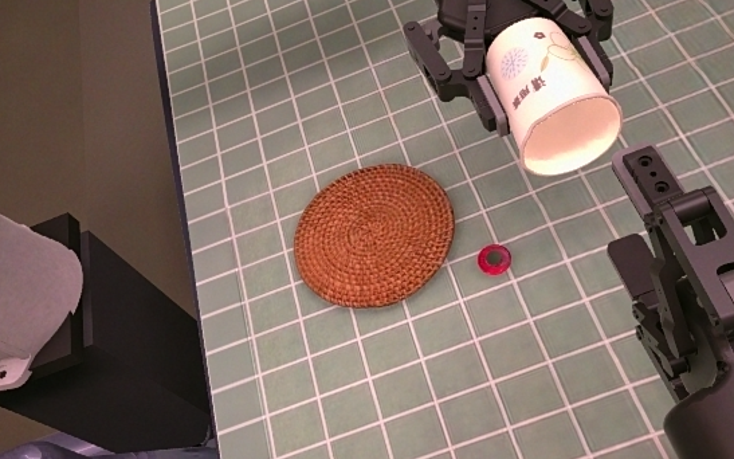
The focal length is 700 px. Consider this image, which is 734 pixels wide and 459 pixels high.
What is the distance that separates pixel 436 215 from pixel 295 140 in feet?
0.63

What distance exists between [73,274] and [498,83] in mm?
477

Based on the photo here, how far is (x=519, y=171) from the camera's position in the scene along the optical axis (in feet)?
2.15

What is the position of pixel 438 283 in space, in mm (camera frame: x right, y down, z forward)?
(63, 48, 619)

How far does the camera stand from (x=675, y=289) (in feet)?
1.07

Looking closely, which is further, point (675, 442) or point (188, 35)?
point (188, 35)

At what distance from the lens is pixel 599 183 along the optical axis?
0.63 metres

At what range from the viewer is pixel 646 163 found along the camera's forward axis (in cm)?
33.2

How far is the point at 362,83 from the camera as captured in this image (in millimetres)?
763

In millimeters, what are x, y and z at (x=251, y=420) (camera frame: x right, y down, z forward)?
(-99, 163, 601)

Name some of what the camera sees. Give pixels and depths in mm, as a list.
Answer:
- brown woven round coaster (377,218): 662 mm
- white paper cup (550,71): 409 mm

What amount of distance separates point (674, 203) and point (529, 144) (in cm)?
16.4

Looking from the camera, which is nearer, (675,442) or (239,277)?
(675,442)

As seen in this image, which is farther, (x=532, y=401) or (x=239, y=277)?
(x=239, y=277)

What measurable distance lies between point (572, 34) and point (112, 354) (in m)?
0.54

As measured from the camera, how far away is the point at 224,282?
680 mm

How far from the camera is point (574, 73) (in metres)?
0.41

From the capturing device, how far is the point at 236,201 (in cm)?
72.6
